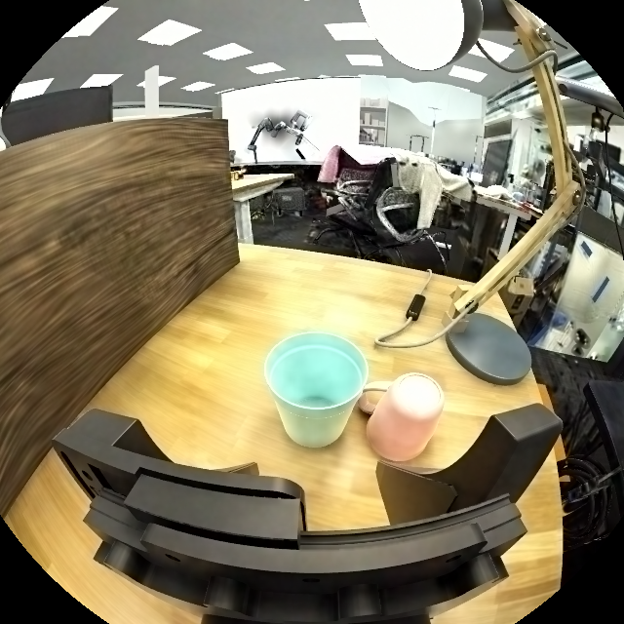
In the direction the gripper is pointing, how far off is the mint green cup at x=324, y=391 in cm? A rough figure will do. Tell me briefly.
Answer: Close to 11 centimeters.
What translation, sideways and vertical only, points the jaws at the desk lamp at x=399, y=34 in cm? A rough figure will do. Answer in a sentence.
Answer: Jog 9 centimeters to the right and 37 centimeters up.
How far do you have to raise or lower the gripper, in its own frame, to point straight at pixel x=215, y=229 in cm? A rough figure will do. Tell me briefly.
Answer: Around 16 centimeters up, I think.
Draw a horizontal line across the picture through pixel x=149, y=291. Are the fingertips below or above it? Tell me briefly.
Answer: The fingertips appear below pixel x=149, y=291 in the picture.
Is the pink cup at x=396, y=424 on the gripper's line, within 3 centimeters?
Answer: no
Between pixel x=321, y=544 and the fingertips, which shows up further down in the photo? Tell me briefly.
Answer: In the photo, pixel x=321, y=544 appears further down.
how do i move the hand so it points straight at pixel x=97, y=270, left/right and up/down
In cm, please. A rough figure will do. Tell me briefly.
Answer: 24 centimeters to the left and 12 centimeters up.
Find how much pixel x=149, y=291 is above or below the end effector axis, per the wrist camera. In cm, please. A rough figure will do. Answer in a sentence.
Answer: Pixel x=149, y=291 is 8 centimeters up.
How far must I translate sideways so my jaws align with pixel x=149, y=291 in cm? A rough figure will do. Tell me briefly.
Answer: Close to 23 centimeters to the left.
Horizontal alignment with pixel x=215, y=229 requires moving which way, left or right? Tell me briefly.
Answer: Going by the photo, left.
